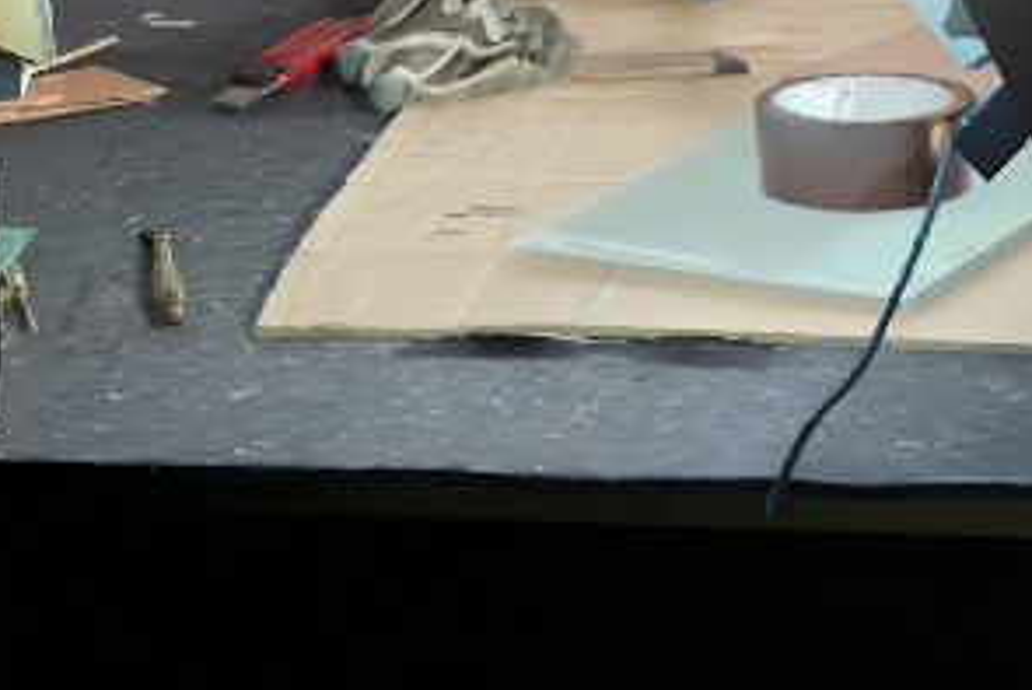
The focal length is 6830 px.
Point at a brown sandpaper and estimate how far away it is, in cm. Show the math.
Location: (617, 71)
Endpoints: (570, 70), (744, 62)
Size in pixels = √((744 − 570)² + (70 − 62)²) = 174 px
Real size ≈ 8.7 cm
Distance from the camera = focal length × real size ÷ size in pixels = 6830 × 8.7 ÷ 174 = 341.5 cm
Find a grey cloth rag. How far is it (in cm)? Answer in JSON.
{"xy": [484, 50], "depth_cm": 337.7}
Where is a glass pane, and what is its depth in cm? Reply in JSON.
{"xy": [659, 211], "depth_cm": 310.0}
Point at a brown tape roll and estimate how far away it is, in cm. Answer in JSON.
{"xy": [844, 134], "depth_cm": 309.0}
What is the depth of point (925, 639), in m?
2.852
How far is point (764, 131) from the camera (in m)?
3.118
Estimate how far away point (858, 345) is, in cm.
295.6
